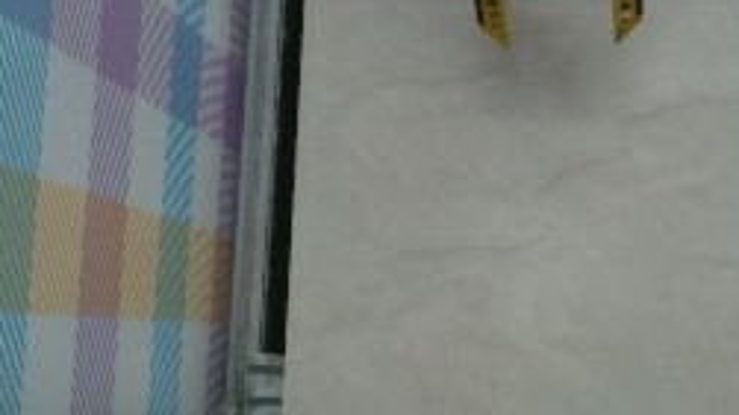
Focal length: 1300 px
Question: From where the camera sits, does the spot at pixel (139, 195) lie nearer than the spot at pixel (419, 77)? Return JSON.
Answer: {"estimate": true}

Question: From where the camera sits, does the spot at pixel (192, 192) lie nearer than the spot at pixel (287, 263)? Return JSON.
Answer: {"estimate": true}

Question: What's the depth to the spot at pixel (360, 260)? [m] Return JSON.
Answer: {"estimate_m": 1.24}

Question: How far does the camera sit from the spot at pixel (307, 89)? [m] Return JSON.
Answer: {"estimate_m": 1.26}

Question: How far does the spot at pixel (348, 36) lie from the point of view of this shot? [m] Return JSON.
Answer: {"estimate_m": 1.26}

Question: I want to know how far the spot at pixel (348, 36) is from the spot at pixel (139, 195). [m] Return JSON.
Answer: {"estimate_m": 0.31}

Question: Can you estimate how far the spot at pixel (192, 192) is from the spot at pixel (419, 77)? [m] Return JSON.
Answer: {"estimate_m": 0.24}

